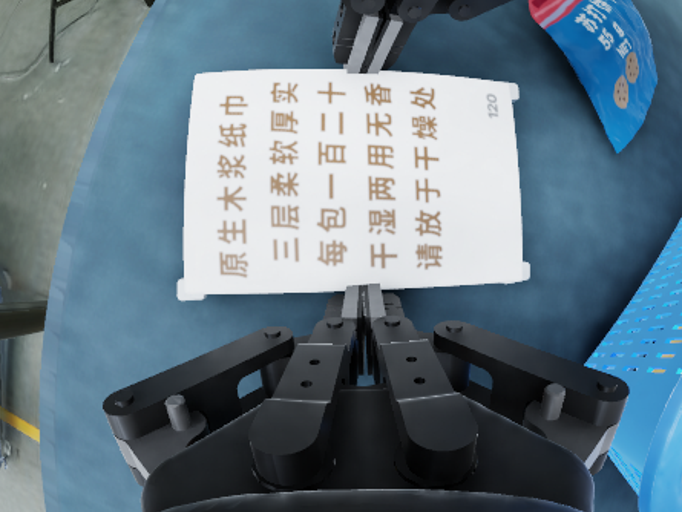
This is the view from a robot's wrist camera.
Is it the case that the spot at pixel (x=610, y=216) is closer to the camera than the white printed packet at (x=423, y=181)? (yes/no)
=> no
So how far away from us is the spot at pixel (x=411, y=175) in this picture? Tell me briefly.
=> Roughly 0.156 m.
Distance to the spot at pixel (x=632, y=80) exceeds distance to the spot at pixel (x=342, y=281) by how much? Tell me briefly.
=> Roughly 0.026 m farther from the camera.
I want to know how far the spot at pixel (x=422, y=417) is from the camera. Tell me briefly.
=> Roughly 0.062 m from the viewpoint.
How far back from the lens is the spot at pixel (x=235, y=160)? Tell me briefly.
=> Around 0.150 m.
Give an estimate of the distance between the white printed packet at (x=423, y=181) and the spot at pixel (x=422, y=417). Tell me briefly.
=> About 0.113 m apart.
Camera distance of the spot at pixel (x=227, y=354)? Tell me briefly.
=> About 0.101 m.
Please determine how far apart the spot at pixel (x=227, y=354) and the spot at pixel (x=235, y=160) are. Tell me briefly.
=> 0.082 m or so.
